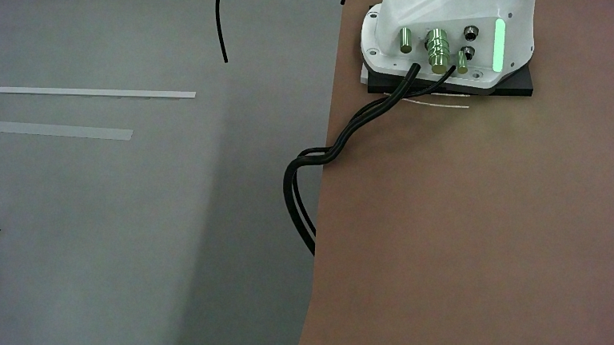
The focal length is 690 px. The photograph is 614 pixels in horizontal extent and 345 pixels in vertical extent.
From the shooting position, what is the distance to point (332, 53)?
2059 mm

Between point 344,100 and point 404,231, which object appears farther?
point 344,100

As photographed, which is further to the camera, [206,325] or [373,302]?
[206,325]

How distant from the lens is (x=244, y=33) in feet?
7.025

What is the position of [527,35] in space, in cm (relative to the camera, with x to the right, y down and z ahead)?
(27.2, -17.0, 85.3)

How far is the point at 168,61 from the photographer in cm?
206.2

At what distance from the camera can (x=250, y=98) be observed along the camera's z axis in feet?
6.370

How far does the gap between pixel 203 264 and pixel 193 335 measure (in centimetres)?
17.9

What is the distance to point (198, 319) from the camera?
148.5cm

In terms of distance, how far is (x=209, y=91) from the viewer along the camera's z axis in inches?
77.49

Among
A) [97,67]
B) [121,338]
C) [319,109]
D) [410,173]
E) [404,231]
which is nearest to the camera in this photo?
[404,231]

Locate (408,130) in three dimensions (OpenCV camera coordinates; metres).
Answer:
(0.123, -0.050, 0.830)

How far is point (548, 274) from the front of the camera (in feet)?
2.263

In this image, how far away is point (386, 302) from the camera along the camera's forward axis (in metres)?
0.676

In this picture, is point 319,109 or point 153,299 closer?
point 153,299

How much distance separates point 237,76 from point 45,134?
0.554 metres

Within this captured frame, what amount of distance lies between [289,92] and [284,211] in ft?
1.403

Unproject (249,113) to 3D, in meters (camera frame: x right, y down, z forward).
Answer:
(-0.157, -0.162, 1.901)

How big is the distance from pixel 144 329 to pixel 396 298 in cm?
93.0

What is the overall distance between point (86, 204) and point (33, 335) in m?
0.359

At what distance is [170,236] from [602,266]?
1127 millimetres

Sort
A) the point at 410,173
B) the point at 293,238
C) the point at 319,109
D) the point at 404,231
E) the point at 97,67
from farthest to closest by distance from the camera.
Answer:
the point at 97,67 > the point at 319,109 > the point at 293,238 > the point at 410,173 > the point at 404,231

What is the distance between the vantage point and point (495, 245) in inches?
28.15
